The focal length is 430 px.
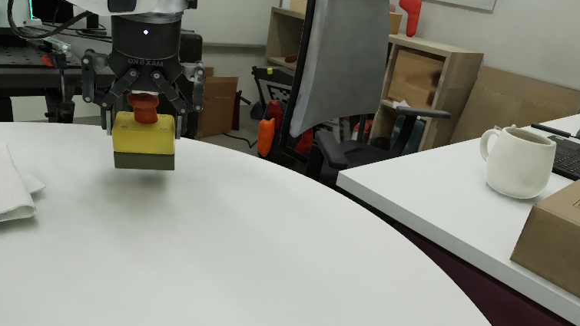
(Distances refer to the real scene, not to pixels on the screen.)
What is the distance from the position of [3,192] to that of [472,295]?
0.582m

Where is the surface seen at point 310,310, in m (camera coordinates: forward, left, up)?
(0.402, -0.019, -0.138)

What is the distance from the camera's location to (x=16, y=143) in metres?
0.622

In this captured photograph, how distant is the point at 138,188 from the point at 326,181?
827 mm

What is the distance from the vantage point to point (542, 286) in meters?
0.510

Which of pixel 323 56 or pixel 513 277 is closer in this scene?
pixel 513 277

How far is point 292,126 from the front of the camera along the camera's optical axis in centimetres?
131.9

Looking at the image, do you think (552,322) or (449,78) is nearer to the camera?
(552,322)

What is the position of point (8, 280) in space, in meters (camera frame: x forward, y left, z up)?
(0.376, 0.246, -0.102)

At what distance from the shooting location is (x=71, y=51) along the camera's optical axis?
92.3cm

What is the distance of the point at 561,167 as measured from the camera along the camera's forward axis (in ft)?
2.974

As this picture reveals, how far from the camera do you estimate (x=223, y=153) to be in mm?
708

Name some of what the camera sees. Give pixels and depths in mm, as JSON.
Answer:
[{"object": "stop button", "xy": [134, 149], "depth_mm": 533}, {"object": "cream mug", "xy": [516, 163], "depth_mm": 713}]

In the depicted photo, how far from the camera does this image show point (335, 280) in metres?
0.450

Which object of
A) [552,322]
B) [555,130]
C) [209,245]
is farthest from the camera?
[555,130]

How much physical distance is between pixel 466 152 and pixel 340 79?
656 mm

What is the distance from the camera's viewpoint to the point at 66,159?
599mm

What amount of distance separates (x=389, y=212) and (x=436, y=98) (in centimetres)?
174.7
